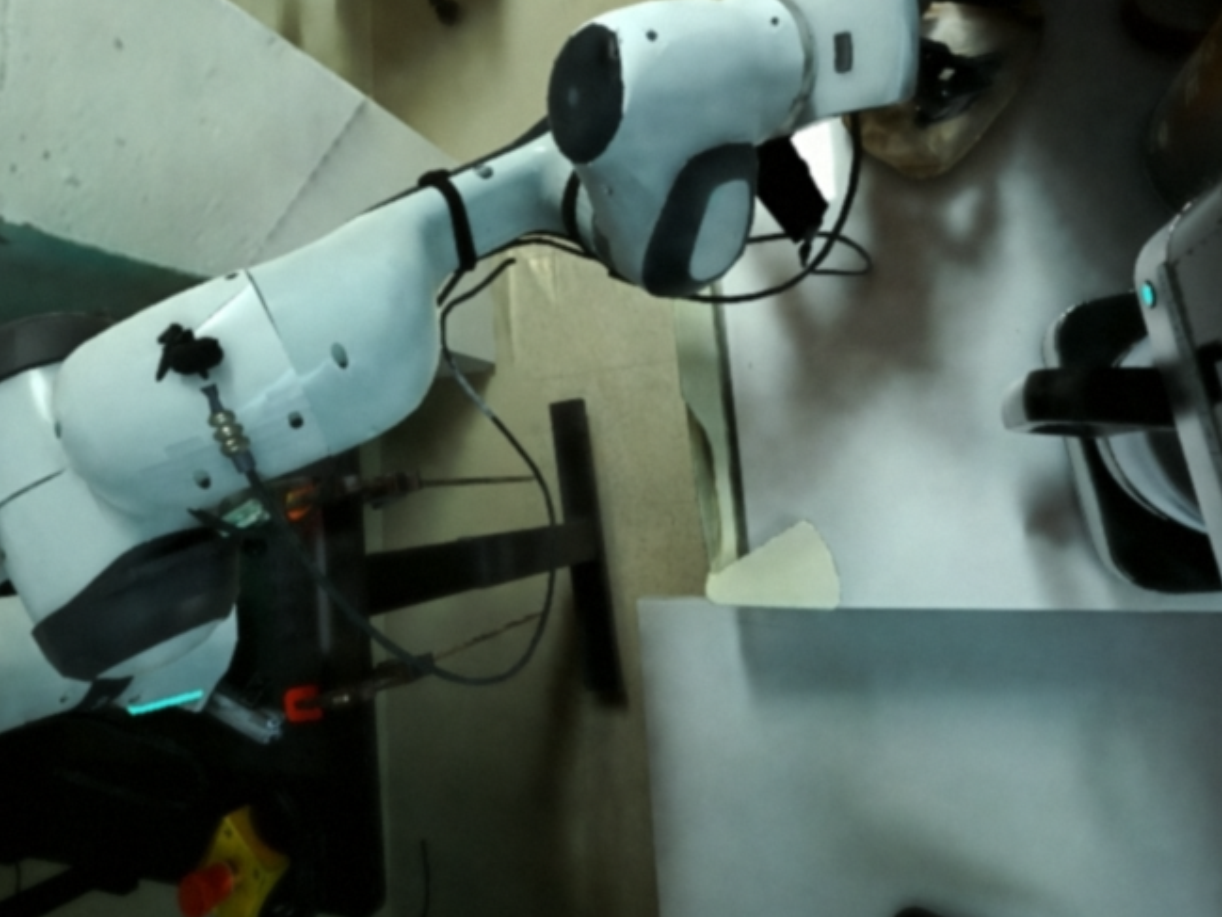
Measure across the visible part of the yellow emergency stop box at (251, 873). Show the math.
Real size ≈ 10.2 cm
Opposite edges: (209, 844), (287, 897)
Apparent size = √((287 − 209)² + (897 − 844)²) = 94 px
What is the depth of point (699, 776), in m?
0.744
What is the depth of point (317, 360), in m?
0.338
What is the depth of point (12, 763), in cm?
94.6
